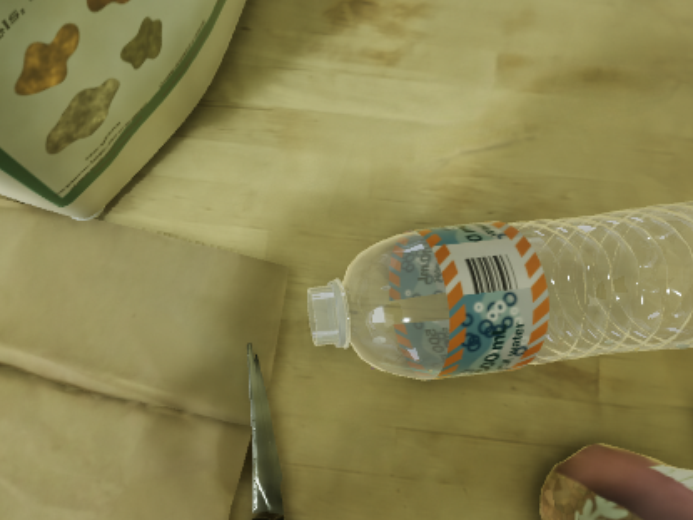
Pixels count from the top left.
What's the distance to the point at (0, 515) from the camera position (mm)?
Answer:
~133 millimeters.
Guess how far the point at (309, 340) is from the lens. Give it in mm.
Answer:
~188 millimeters.
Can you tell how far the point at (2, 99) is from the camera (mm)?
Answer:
~95 millimeters.
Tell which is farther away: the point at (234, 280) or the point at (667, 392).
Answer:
The point at (667, 392).
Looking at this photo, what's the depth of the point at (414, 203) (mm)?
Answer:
~218 millimeters.
